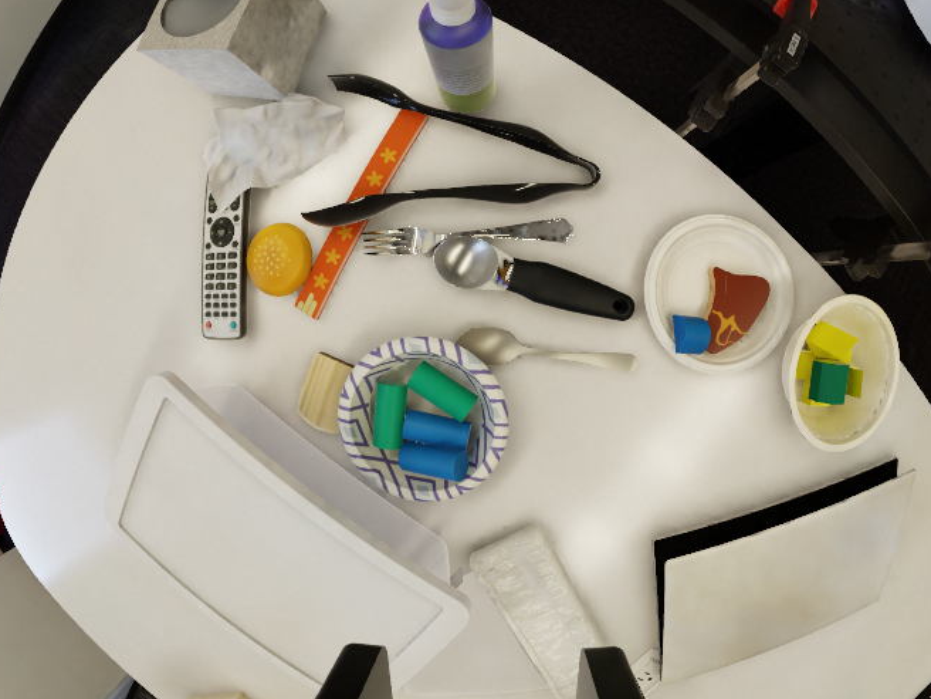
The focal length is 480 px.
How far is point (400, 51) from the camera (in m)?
0.391
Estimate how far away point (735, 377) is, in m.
0.438
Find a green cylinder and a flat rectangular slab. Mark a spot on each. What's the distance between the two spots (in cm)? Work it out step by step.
Green cylinder: at (433, 380), depth ~ 40.4 cm
Flat rectangular slab: at (826, 560), depth ~ 43.0 cm
Difference in the image plane ~ 48.7 cm
Depth difference = 43.0 - 40.4 = 2.6 cm
Straight-line distance = sqrt(difference in the image plane**2 + depth difference**2) = sqrt(48.7**2 + 2.6**2) = 48.8 cm
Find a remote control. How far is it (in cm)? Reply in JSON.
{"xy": [223, 257], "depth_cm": 39.7}
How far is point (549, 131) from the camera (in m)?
0.405
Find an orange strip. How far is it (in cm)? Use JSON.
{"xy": [339, 242], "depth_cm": 41.5}
